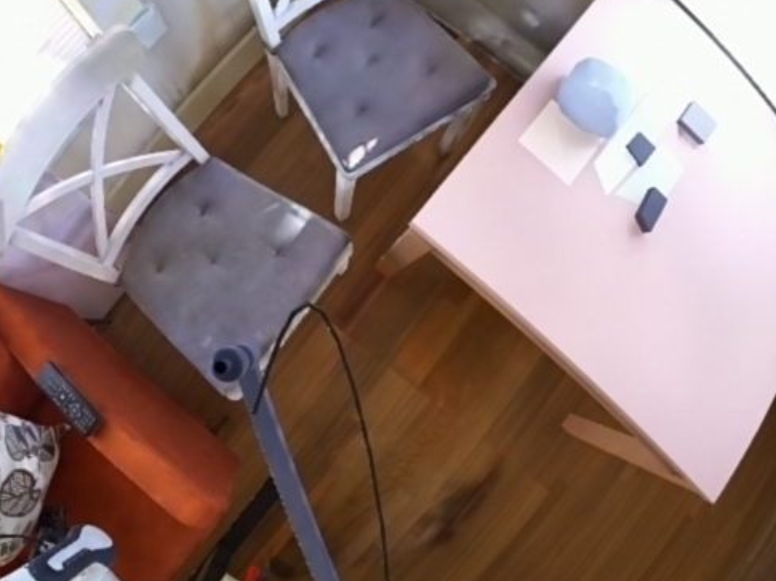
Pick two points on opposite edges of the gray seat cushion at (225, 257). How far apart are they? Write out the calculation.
Actual size ≈ 39.0 cm
Edge pixels: (166, 336), (275, 192)
Apparent size = sqrt((275 - 166)^2 + (336 - 192)^2) = 181 px
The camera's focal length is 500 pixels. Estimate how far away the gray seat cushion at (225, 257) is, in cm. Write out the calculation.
Depth = focal length * actual size / apparent size = 500 * 39.0 / 181 = 107.7 cm
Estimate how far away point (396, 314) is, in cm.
154.6
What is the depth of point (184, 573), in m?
1.504
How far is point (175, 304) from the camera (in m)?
1.023
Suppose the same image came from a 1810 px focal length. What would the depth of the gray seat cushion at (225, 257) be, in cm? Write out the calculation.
Depth = focal length * actual size / apparent size = 1810 * 39.0 / 181 = 390.0 cm
